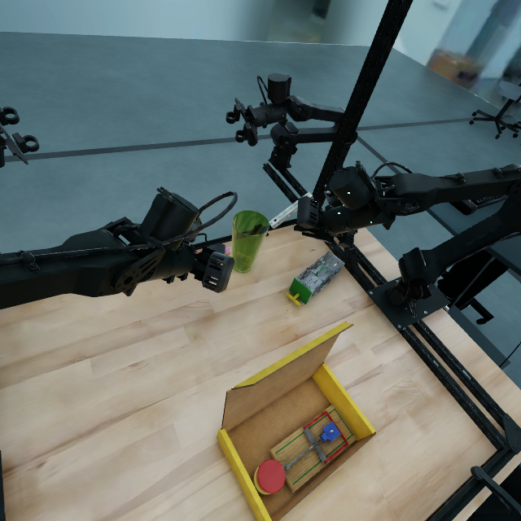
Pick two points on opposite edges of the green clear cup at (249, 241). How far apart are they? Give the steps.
Real span ≈ 7.4 cm
Edges: (232, 241), (262, 242)
Span in pixels = √((262 - 232)² + (242 - 241)²) = 30 px
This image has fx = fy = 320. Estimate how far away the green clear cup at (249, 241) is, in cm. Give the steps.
Depth = focal length × real span / span in pixels = 320 × 7.4 / 30 = 78.9 cm
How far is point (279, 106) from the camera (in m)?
0.951
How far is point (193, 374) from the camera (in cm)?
65.1
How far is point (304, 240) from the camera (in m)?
0.966
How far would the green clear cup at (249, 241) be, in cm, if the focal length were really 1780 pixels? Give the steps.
Depth = focal length × real span / span in pixels = 1780 × 7.4 / 30 = 439.1 cm
